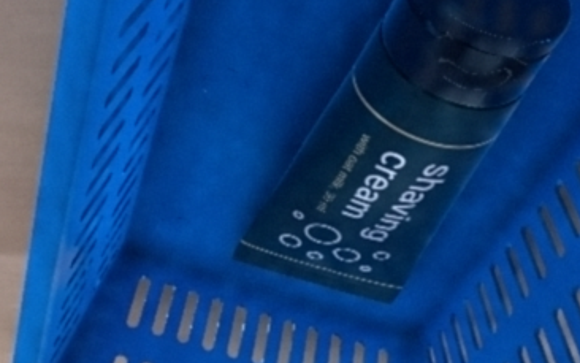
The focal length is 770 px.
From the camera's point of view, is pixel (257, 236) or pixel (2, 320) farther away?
Of the pair pixel (2, 320) and pixel (257, 236), the one farther out is pixel (2, 320).
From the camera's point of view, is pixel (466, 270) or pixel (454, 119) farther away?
Of the pair pixel (454, 119) and pixel (466, 270), the one farther out is pixel (466, 270).
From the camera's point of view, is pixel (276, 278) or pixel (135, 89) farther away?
Of the pair pixel (135, 89) and pixel (276, 278), the one farther out is pixel (276, 278).
